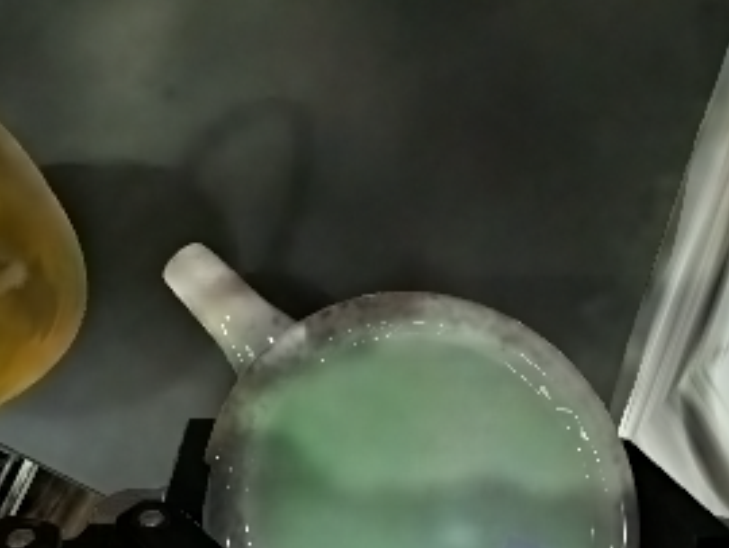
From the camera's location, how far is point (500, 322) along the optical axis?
13.9 cm

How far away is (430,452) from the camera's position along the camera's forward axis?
13.6 centimetres

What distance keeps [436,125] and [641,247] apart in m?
0.079

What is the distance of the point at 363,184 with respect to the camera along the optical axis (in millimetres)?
239

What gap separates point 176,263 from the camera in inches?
6.18

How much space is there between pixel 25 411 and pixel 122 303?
0.154ft

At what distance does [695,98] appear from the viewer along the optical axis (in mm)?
260

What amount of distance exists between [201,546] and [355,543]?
0.134ft

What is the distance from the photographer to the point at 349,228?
236 mm

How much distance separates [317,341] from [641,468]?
6.8cm

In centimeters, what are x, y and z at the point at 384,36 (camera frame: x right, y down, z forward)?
(0.5, -8.6, 24.8)

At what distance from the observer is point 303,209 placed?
0.769ft

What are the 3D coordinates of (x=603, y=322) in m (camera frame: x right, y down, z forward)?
(0.075, 0.015, 0.243)

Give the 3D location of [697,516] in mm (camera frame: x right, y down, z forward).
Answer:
(55, 41, 130)

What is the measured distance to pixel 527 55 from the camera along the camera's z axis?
0.254m

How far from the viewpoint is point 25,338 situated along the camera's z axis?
14.3 centimetres
